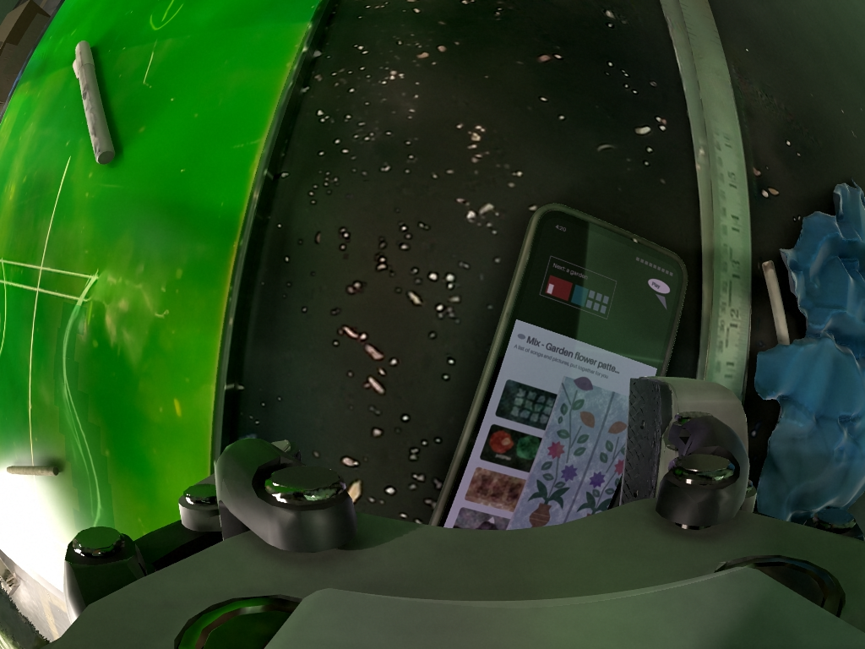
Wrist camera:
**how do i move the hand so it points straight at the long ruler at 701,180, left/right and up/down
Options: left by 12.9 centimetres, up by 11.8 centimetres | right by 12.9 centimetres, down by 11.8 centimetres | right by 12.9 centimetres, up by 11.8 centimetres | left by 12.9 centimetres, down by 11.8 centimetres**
right by 12.9 centimetres, up by 11.8 centimetres

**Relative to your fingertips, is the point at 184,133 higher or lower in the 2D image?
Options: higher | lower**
higher

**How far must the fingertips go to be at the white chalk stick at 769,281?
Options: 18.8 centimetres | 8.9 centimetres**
18.8 centimetres

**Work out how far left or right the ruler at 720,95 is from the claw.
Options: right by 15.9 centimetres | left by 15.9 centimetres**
right by 15.9 centimetres

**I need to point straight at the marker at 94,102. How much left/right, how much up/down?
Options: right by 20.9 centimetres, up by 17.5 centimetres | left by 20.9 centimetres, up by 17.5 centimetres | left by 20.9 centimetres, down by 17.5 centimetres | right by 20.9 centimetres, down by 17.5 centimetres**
left by 20.9 centimetres, up by 17.5 centimetres

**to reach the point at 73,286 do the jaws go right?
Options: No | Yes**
No

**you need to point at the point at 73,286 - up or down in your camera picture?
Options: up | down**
up

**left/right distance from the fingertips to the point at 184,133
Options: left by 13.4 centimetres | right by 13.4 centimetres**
left by 13.4 centimetres

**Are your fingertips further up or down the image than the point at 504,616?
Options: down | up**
up

